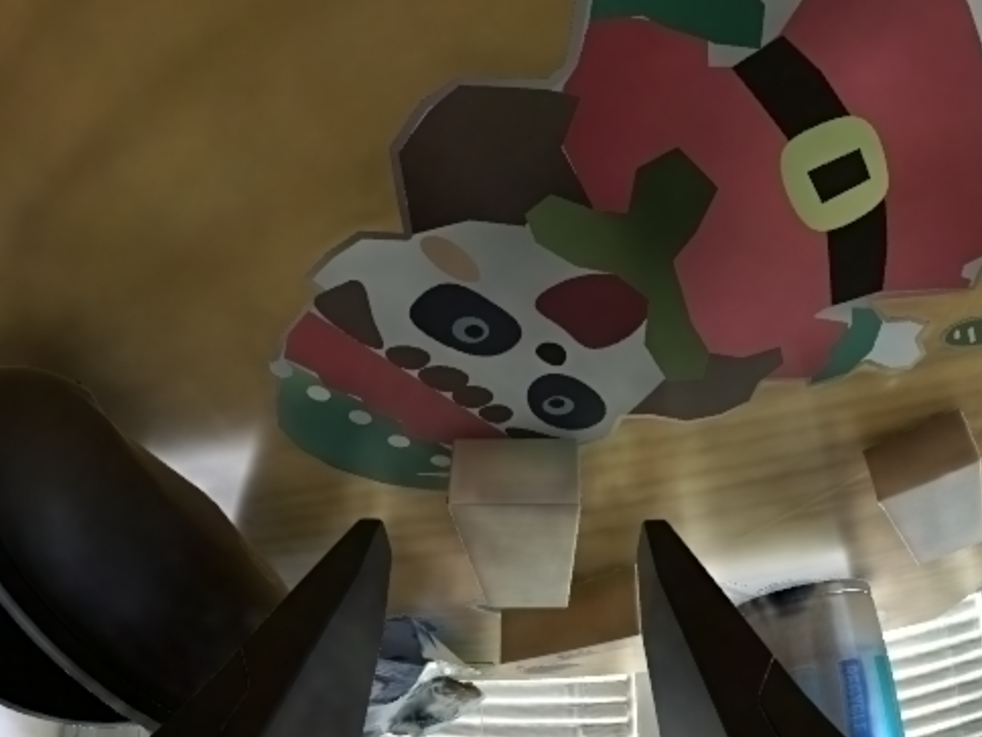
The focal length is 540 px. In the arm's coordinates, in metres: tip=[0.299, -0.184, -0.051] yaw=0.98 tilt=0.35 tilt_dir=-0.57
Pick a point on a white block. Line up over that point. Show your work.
White block: at (940, 520)
Going straight down, the gripper lands at: (512, 509)
Error right in the picture ≈ 0.110 m
Error up in the picture ≈ -0.017 m
Picture right, in the arm's axes = (cos(yaw), sin(yaw)) = (cos(0.98), sin(0.98)) = (0.557, 0.830)
Picture up, in the arm's axes = (-sin(yaw), cos(yaw)) = (-0.830, 0.557)
Move = error right × picture right + error up × picture up = 0.110 × (0.557, 0.830) + (-0.017) × (-0.830, 0.557) = (0.075, 0.082) m
New position = tip + move = (0.299, -0.184) + (0.075, 0.082) = (0.374, -0.102) m
Distance to move = √(0.075² + 0.082²) = 0.111 m
Lined up to begin with (within 0.02 m)? 0.111 ≥ 0.02, so no
